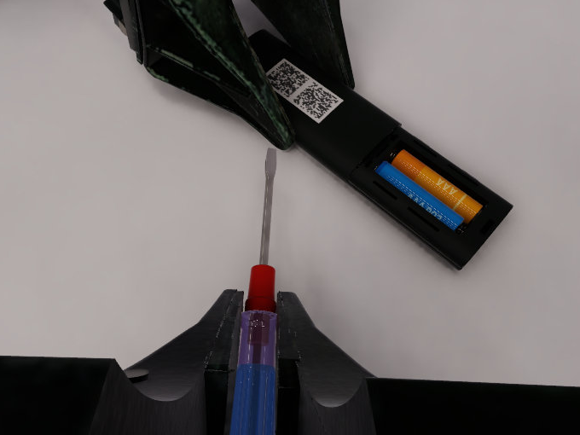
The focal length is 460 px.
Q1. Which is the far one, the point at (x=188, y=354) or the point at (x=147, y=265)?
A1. Measured from the camera, the farther of the point at (x=188, y=354) and the point at (x=147, y=265) is the point at (x=147, y=265).

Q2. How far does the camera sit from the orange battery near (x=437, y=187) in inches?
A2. The camera depth at the orange battery near (x=437, y=187) is 8.0 inches.

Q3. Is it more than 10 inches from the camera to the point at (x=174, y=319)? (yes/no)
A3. No.

